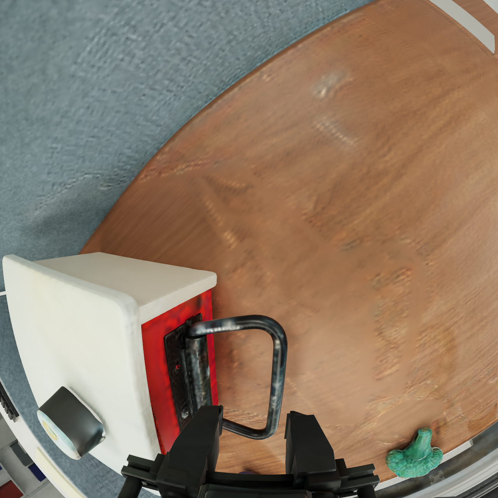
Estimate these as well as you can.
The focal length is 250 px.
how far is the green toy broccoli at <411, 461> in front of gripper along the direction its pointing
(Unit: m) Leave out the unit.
0.010
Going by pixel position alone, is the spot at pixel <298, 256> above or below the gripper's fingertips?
Above
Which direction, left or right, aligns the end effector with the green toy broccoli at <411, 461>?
right
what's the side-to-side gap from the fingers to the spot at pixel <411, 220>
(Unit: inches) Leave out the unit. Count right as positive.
4.0
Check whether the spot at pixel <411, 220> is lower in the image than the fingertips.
No
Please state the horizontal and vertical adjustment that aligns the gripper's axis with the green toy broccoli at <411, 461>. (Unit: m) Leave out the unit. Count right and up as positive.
[0.138, -0.099]
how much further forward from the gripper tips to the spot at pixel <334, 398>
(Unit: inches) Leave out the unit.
2.1
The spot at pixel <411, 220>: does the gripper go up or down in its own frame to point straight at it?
up
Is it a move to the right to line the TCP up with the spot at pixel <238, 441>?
No
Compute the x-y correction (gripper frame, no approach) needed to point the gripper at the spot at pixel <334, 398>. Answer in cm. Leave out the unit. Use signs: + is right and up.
[6.4, -3.5]
